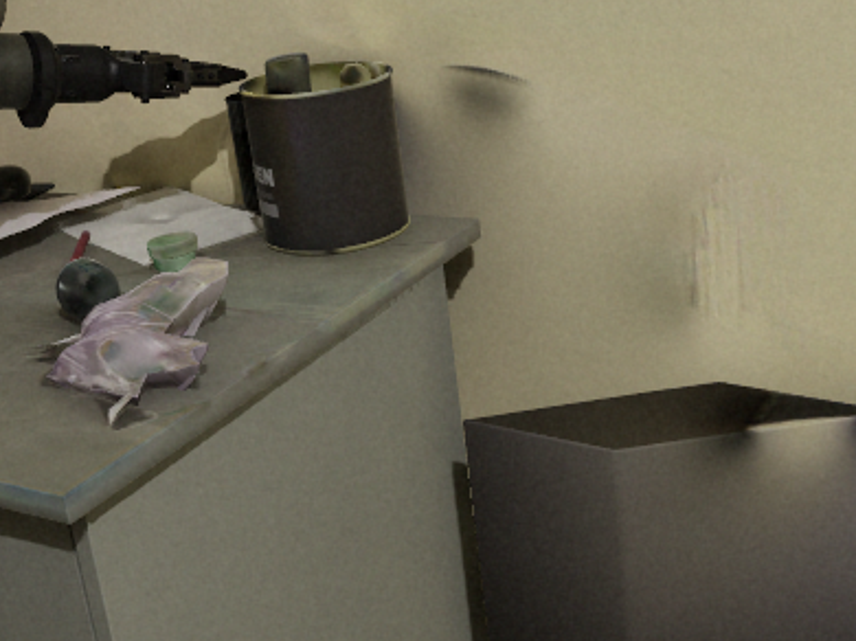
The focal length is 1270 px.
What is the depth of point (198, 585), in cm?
83.4
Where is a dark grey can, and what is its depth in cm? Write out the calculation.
Position in the image: (356, 183)
Endpoints: (254, 168), (398, 150)
Size in the image = √((398 − 254)² + (168 − 150)²) = 145 px
Physical size ≈ 12.2 cm
Distance = focal length × physical size / size in the image = 1270 × 12.2 / 145 = 106.9 cm
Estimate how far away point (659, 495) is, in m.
0.96
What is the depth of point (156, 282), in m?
0.92
